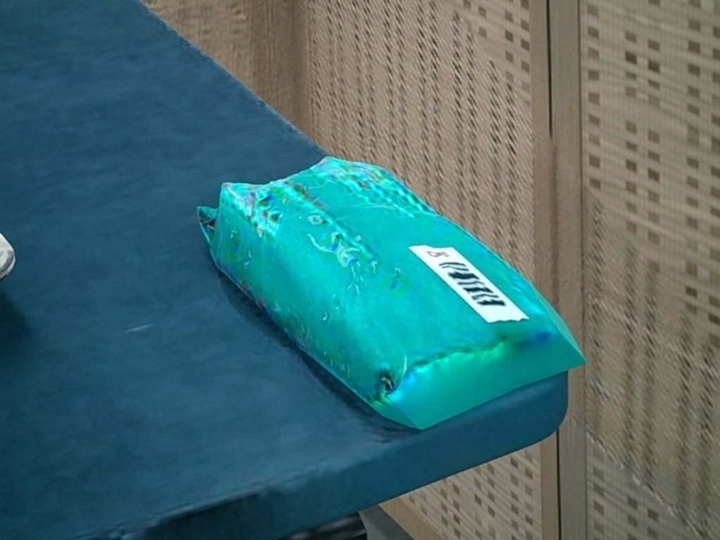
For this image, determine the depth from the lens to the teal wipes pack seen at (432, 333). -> 0.86 m
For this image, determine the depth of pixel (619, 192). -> 1.53 m
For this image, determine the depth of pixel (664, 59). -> 1.44 m
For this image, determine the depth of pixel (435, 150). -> 1.75 m
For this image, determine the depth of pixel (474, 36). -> 1.64 m
